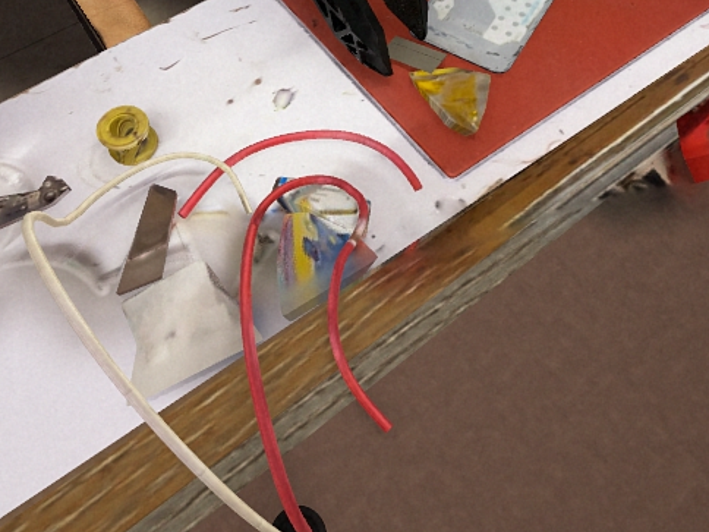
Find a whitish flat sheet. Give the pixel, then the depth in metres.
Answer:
(191,337), 0.233 metres

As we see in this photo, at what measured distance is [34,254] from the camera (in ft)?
0.473

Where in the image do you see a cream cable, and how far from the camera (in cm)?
(88, 343), 13.3 cm

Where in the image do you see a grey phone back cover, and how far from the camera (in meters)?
(479, 9), 0.328 meters

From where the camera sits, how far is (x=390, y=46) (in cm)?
31.2

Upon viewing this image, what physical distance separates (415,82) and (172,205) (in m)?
0.169

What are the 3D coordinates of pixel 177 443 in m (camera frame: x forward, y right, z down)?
(0.140, -0.054, 0.055)

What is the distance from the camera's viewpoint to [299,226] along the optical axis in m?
0.248

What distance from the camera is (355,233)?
245mm

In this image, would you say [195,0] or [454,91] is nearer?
[454,91]

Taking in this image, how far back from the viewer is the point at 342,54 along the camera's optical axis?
0.310 m

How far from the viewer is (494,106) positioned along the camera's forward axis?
0.300 metres

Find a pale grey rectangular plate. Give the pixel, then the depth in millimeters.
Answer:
(397, 47), 311 millimeters

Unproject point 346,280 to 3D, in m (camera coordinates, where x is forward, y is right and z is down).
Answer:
(0.244, -0.005, 0.008)

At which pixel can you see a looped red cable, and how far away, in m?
(353, 386), 0.212 m

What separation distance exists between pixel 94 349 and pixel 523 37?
320 millimetres

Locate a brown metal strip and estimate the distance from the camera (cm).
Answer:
(160, 200), 26.1 cm

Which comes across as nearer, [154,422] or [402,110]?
[154,422]

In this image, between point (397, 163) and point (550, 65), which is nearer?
point (397, 163)

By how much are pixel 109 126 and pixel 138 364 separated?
0.141 meters

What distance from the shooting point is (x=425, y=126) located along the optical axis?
0.959 feet

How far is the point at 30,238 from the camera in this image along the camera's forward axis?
0.149m
